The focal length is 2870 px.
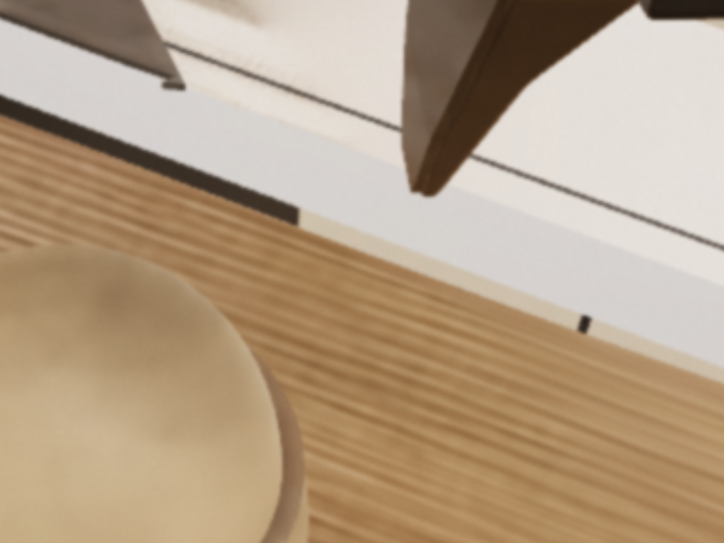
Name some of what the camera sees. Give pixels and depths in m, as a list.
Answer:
- wooden egg (49, 391): 0.253 m

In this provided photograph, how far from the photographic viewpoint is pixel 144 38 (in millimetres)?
521

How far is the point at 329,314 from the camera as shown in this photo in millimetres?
464

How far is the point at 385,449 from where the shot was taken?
0.445 meters

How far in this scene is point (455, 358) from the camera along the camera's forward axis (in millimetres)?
458

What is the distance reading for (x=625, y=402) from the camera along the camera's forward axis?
1.489 feet

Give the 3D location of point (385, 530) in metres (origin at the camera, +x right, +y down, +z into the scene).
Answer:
(0.004, 0.039, 0.435)

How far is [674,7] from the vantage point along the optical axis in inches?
7.50

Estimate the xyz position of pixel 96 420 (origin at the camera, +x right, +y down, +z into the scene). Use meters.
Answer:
(-0.023, 0.013, 0.253)

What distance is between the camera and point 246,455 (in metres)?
0.262

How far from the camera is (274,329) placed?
46.1 centimetres

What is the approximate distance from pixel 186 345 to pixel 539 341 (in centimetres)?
20.6

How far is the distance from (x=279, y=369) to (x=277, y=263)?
0.075ft
